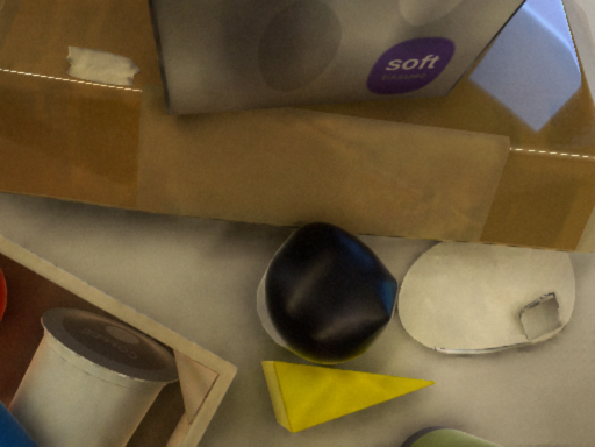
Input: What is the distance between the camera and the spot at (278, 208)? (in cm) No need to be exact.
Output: 17 centimeters
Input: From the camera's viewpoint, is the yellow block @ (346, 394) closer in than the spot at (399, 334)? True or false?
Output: true
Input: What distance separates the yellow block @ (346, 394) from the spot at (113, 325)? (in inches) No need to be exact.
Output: 4 inches
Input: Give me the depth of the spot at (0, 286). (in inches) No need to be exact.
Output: 6 inches
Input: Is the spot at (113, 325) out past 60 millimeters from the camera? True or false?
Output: true
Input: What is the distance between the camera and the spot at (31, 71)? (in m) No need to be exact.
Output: 0.14 meters
